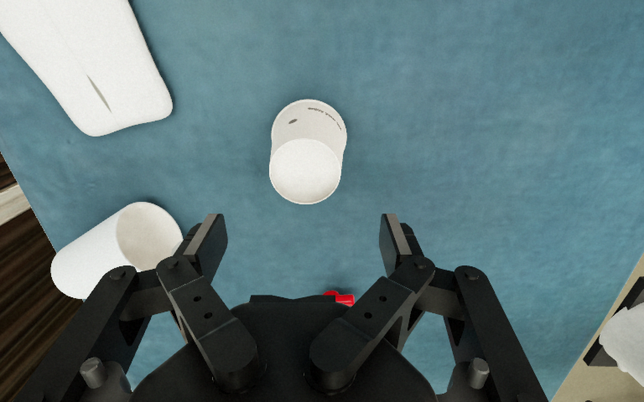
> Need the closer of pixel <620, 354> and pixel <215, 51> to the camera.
Pixel <215, 51>
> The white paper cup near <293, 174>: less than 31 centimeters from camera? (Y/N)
Y
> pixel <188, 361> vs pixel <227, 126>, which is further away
Pixel <227, 126>
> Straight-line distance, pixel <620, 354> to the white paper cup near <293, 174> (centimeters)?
52.2 centimeters
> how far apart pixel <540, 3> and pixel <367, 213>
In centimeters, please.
23.7 centimeters
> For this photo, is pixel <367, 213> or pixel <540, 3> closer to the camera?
Pixel <540, 3>
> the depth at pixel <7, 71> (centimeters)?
27.5 centimeters
